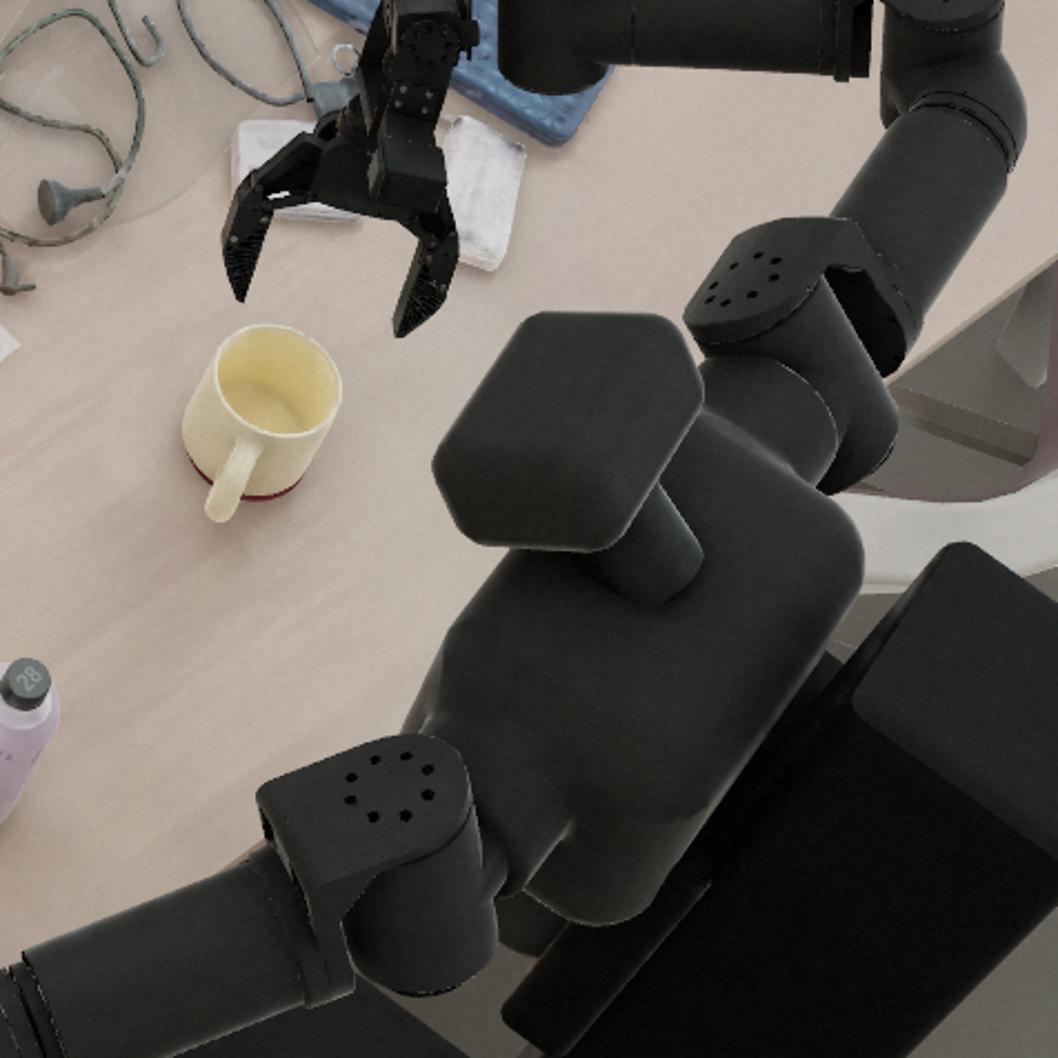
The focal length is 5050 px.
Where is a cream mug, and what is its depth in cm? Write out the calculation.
Position in the image: (254, 416)
Opposite edges: (206, 514), (302, 333)
Apparent size = √((302 - 206)² + (514 - 333)²) = 205 px
True size ≈ 14.7 cm
Distance from the camera = focal length · true size / apparent size = 5050 · 14.7 / 205 = 362.1 cm
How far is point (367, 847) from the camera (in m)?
2.751
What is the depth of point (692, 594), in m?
2.890
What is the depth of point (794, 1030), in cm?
299.3
